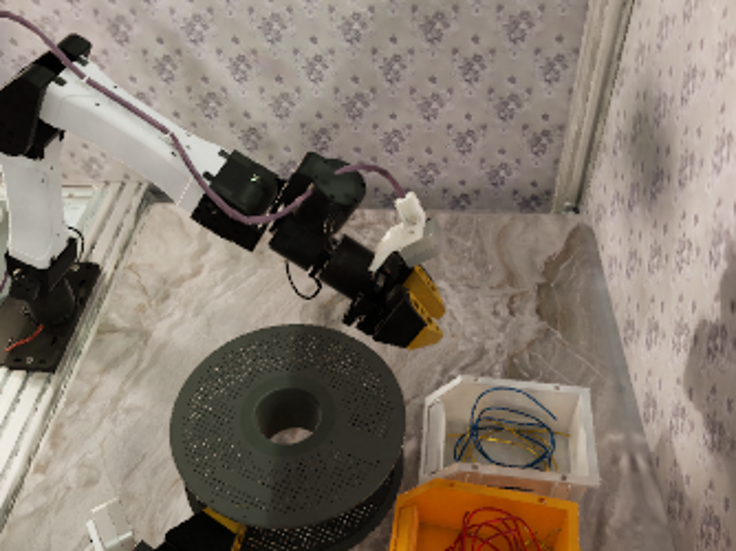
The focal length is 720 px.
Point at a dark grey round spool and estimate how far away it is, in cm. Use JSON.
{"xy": [340, 404], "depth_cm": 61.6}
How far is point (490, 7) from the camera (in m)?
0.991
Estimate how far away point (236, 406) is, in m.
0.619
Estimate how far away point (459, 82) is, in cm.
107.4
